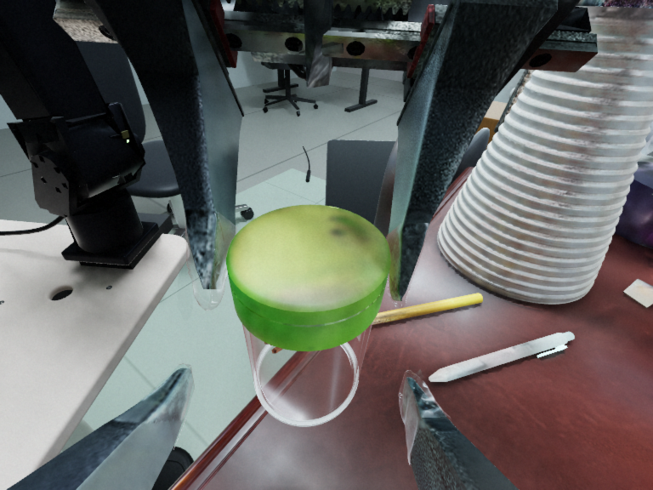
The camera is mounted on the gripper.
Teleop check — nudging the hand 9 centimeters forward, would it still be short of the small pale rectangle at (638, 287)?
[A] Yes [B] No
A
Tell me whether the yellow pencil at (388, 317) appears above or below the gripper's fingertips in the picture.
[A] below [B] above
B
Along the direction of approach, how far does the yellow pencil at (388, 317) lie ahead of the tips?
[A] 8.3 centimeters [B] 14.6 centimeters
B
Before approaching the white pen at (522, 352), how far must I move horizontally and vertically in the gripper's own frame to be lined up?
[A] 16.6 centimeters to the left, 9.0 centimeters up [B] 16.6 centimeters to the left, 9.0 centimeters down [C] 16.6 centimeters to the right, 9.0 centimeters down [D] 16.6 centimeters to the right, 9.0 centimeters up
C
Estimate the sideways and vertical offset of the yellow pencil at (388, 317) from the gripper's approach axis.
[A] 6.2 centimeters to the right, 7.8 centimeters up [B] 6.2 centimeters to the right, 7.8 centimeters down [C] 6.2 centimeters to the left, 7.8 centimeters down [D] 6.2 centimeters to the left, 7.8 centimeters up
B
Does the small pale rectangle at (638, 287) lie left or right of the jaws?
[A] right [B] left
A
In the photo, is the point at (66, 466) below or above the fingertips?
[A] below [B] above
A
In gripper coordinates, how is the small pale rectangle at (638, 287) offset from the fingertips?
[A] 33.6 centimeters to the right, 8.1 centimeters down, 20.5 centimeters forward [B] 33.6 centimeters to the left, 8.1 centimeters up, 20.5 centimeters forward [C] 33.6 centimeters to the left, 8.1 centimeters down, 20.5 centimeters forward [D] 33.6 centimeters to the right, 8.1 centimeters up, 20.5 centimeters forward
A
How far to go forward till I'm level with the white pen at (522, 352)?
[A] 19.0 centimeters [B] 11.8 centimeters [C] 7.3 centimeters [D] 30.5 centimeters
B
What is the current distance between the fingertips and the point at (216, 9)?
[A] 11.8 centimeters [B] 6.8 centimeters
A
